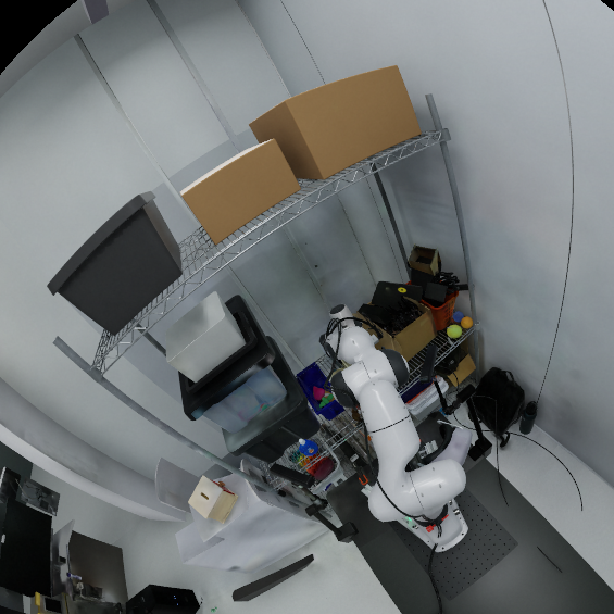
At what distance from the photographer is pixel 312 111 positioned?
28.85 inches

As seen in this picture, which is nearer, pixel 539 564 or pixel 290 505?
pixel 539 564

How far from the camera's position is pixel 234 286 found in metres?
1.942

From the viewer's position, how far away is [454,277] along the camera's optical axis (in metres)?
1.266

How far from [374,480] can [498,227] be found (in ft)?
3.677

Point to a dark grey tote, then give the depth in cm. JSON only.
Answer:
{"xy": [145, 270], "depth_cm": 72.8}

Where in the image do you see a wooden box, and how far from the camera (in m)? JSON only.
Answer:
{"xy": [212, 495], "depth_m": 1.111}

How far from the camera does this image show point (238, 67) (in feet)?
4.543

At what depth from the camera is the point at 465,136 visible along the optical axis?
851 millimetres

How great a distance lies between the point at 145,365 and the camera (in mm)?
1828

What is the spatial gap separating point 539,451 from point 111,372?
9.288 ft

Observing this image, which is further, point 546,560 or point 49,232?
point 49,232

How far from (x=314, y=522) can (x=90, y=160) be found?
239.7 cm

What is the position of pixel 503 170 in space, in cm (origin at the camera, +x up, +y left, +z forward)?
(49.7, -64.4, 80.3)

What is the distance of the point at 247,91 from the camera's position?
1.476 metres

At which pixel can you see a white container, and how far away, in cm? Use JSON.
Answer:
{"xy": [197, 353], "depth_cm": 103.2}

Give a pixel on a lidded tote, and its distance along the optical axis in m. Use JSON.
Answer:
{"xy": [247, 370], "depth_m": 1.023}

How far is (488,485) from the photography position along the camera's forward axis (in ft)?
2.604

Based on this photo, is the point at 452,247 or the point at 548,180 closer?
the point at 548,180

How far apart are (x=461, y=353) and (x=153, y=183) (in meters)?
2.152

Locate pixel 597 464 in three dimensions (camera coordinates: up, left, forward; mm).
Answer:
(-831, -1637, 944)
